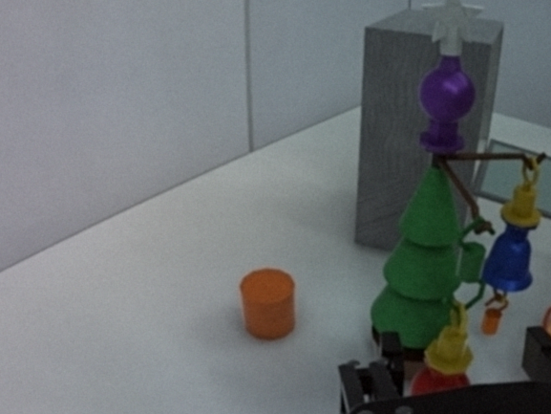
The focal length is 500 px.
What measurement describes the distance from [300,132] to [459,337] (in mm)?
527

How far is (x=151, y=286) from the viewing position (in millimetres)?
450

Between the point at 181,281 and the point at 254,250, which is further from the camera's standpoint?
the point at 254,250

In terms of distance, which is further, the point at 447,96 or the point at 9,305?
the point at 9,305

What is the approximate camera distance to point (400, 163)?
0.426 meters

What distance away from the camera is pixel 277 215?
548 millimetres

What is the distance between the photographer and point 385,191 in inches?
17.62

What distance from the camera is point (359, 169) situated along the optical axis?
0.450 metres

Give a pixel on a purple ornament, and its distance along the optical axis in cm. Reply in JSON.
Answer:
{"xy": [454, 95], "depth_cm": 24.2}

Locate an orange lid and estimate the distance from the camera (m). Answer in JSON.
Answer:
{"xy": [273, 296], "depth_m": 0.372}

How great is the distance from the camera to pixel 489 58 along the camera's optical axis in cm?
34.6

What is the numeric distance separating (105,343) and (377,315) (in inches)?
8.65

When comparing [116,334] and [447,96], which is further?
[116,334]

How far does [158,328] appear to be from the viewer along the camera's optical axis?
0.403 metres

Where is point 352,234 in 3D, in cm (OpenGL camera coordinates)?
(7.9, -2.9, -51.1)

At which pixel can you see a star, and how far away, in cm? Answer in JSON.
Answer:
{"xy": [453, 30], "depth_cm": 23.4}

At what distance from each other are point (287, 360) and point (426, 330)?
11.2cm

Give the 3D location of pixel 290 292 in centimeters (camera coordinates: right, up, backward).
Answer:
(1.1, -6.4, -37.6)

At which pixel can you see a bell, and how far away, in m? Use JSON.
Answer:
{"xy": [498, 274], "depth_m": 0.312}

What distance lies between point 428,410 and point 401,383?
0.122 ft

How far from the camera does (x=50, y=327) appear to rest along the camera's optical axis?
402 mm
